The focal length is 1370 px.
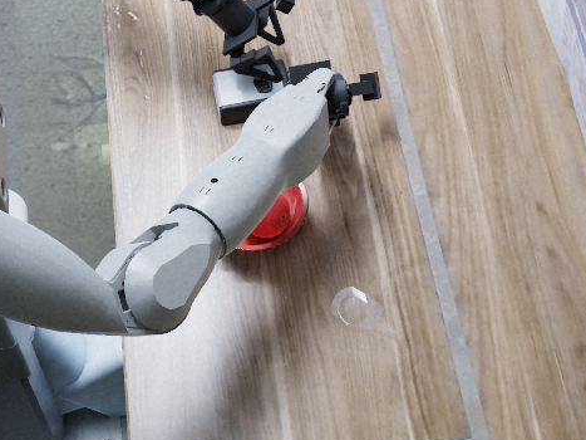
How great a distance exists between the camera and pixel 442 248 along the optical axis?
205.3 centimetres

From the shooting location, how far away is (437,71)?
2.236 m

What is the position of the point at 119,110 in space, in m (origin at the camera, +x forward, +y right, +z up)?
(2.215, -0.280, 0.178)

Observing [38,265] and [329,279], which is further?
[329,279]

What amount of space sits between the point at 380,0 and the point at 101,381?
845mm

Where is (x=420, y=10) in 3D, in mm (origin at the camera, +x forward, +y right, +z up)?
(2307, 217, 353)

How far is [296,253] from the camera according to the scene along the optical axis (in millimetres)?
2058

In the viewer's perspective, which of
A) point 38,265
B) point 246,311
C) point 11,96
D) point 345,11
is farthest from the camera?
point 11,96

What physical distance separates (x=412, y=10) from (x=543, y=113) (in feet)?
0.983

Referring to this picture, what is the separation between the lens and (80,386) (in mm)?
2488

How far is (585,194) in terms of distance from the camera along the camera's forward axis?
2097 millimetres

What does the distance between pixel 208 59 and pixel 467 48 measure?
1.407 ft

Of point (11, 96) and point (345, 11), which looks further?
point (11, 96)

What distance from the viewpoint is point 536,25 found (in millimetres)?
2281

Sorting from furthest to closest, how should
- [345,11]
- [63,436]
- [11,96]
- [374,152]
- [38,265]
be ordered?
[11,96], [63,436], [345,11], [374,152], [38,265]

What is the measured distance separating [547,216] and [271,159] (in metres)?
0.484

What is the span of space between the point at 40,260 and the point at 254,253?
0.536 metres

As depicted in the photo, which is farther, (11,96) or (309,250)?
(11,96)

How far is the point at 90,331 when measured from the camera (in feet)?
5.423

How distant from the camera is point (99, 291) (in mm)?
1639

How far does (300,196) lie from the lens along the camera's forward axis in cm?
205.2

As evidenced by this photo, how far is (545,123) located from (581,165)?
0.312 feet

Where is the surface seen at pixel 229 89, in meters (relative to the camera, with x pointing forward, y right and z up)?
(2.178, -0.102, 0.207)
